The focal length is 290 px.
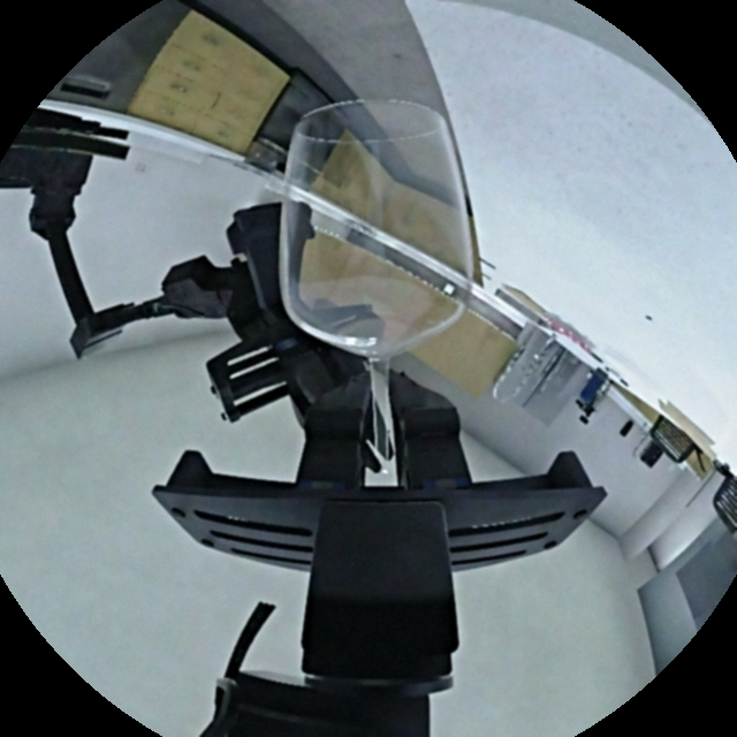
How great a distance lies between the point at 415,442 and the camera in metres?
0.09

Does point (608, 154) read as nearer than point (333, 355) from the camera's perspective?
Yes

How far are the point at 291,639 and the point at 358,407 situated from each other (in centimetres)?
172.9

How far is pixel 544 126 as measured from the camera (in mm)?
102

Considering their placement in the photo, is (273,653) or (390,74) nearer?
(273,653)

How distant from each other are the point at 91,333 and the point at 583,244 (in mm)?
621

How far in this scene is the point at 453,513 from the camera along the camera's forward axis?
0.210ft

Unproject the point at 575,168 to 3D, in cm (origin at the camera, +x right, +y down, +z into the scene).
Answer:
(13.2, -12.7, 12.1)

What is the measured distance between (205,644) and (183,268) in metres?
1.63

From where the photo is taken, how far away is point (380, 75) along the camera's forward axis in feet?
3.64

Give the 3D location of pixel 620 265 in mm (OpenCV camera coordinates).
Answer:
(240, -98, 192)

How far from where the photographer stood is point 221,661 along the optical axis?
73.7 centimetres

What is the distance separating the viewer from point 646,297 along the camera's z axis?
19.7cm

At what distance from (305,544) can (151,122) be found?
1.91 metres

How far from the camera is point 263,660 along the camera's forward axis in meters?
0.84

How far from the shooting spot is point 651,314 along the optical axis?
0.717 ft

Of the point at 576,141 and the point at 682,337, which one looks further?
the point at 682,337
